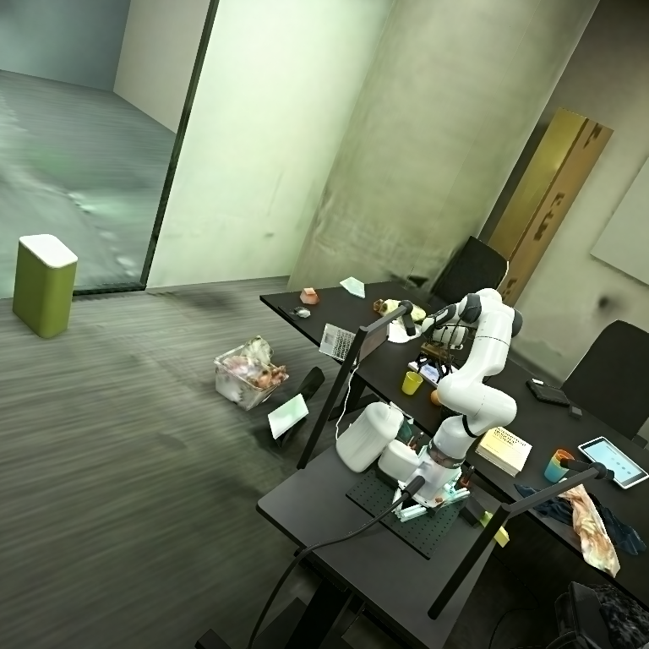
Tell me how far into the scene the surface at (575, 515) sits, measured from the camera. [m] 2.21
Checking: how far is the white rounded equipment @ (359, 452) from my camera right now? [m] 1.91
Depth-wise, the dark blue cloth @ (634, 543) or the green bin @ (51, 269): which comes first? dark blue cloth
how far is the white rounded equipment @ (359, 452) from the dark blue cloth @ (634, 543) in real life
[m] 1.18
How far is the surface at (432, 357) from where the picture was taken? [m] 2.52
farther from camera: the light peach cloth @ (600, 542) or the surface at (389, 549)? light peach cloth @ (600, 542)
